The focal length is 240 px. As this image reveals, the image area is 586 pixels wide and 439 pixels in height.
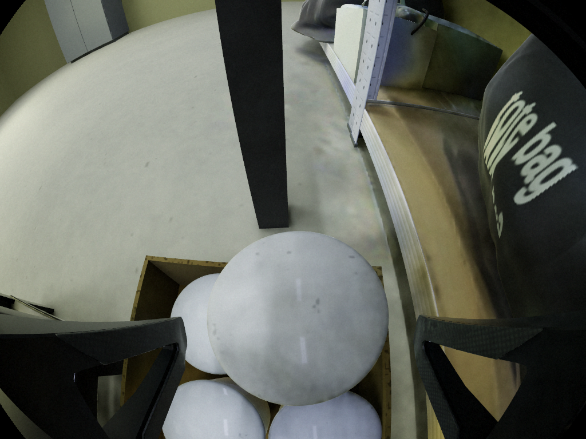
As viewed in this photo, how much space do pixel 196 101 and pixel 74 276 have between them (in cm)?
50.7

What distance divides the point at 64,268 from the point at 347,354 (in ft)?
1.591

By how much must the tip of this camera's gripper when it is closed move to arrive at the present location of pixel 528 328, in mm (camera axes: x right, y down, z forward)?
(50, -22, -53)

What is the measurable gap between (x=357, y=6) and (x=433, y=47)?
0.198 metres

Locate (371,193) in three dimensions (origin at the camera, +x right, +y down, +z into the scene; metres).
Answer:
(0.126, -0.042, 0.370)

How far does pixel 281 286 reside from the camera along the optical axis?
0.359 feet

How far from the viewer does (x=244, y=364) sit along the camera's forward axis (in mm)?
93

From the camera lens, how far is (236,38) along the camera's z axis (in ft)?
0.410

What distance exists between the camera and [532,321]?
34mm

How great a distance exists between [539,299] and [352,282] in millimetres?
168

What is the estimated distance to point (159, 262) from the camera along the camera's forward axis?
0.714ft

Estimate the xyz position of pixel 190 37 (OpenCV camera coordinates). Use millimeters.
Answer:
(-622, -1104, 1054)

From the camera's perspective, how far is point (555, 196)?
0.087 metres

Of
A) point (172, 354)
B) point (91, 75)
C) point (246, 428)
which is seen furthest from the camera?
point (91, 75)

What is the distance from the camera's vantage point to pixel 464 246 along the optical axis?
0.223m

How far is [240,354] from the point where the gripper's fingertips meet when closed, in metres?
0.034

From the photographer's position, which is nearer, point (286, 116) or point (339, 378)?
point (339, 378)

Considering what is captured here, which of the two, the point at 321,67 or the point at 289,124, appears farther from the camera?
the point at 321,67

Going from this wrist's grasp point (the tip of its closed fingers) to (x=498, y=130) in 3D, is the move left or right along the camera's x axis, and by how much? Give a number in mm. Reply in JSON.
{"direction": "right", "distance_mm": 178}

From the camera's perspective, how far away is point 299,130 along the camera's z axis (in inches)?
18.05

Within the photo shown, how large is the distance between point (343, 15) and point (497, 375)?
2.229 feet

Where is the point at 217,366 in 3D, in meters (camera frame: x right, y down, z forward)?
(-0.062, 0.120, 0.162)

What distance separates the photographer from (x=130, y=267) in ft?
0.978

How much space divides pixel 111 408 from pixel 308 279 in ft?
1.142

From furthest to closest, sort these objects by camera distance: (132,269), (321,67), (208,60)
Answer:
(208,60) > (321,67) > (132,269)

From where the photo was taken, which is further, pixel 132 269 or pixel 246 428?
pixel 132 269

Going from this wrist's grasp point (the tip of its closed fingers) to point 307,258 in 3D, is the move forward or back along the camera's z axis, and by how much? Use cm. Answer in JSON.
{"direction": "forward", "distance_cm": 3.5}
